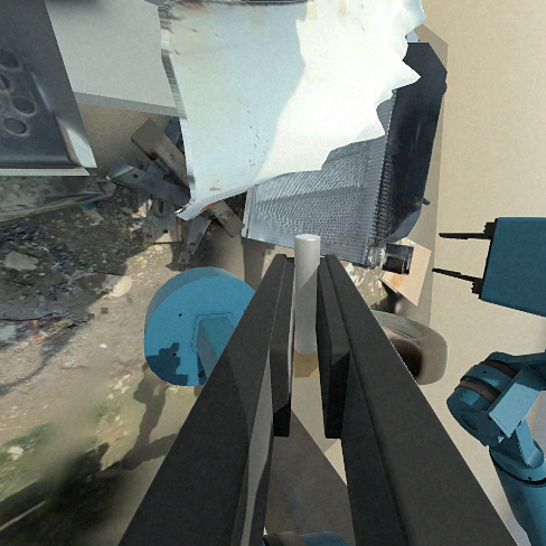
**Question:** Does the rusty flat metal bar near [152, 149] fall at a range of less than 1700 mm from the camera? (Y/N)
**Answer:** Y.

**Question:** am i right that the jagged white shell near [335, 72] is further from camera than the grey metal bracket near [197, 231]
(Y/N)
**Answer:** N.

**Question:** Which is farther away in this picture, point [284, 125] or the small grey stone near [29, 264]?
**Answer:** The small grey stone near [29, 264].

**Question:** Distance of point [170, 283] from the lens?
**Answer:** About 1094 mm.

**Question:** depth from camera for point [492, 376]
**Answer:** About 345 mm.

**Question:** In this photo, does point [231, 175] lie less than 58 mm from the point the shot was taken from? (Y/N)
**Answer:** N.

